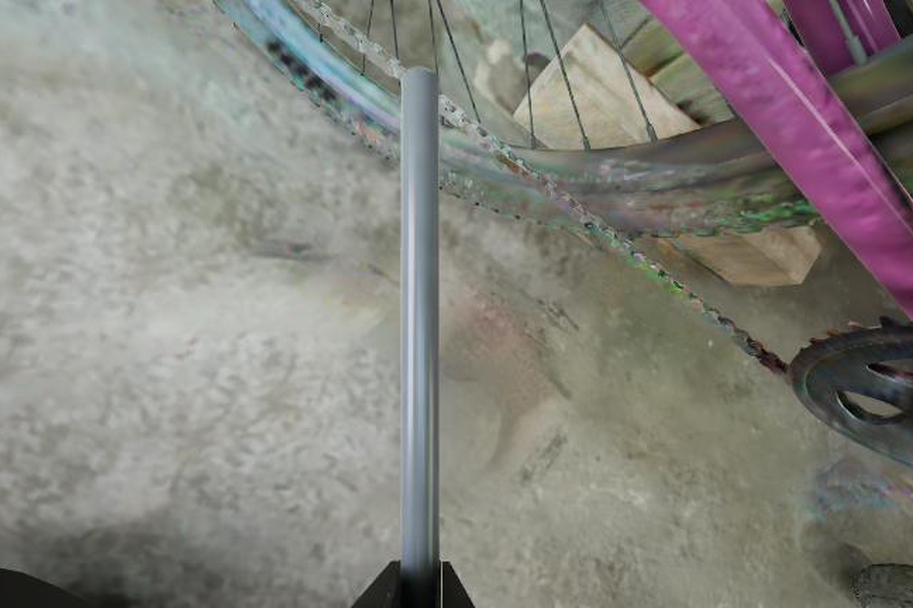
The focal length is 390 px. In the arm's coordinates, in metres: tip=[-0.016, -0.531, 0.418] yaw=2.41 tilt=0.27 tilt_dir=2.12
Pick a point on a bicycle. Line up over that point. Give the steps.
Bicycle: pixel (909, 152)
Where the gripper would land: (353, 344)
Error right in the image ≈ 0.199 m
Error up in the image ≈ 0.105 m
Image right, in the arm's axes = (cos(yaw), sin(yaw)) = (cos(2.41), sin(2.41)) = (-0.744, 0.668)
Image up, in the arm's axes = (-sin(yaw), cos(yaw)) = (-0.668, -0.744)
Move = error right × image right + error up × image up = 0.199 × (-0.744, 0.668) + 0.105 × (-0.668, -0.744) = (-0.218, 0.055) m
Target = tip + move = (-0.016, -0.531) + (-0.218, 0.055) = (-0.234, -0.476) m
Length of the move = √((-0.218)² + 0.055²) = 0.225 m
Lined up already (within 0.02 m)? 0.225 ≥ 0.02, so no
